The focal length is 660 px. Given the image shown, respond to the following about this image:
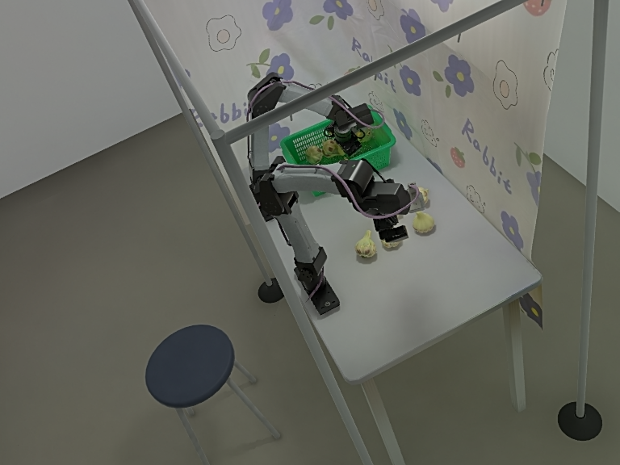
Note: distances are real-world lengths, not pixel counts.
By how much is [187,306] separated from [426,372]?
1.172 metres

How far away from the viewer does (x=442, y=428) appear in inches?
91.52

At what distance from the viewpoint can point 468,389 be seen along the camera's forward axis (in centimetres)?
240.0

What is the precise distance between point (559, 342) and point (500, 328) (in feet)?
0.724

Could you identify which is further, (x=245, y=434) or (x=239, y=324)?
(x=239, y=324)

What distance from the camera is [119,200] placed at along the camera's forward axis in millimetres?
3764

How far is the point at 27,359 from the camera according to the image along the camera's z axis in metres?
3.090

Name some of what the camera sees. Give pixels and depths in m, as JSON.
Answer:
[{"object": "pale yellow garlic bulb", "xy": [364, 249], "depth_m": 1.925}, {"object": "stool", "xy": [171, 373], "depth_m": 2.225}]

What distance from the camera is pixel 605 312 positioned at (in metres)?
2.467

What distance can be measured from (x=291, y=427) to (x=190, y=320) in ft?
2.531

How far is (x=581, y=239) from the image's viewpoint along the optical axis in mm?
2727

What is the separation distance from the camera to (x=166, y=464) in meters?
2.515

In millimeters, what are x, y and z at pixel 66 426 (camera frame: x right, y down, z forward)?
(-1024, 817, 2763)

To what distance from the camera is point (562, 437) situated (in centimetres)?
219.2

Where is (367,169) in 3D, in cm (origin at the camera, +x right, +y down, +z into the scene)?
(13.0, -14.1, 148.2)

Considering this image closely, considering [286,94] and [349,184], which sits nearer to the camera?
[349,184]

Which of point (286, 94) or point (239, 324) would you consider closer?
point (286, 94)

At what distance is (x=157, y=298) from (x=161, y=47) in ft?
6.645
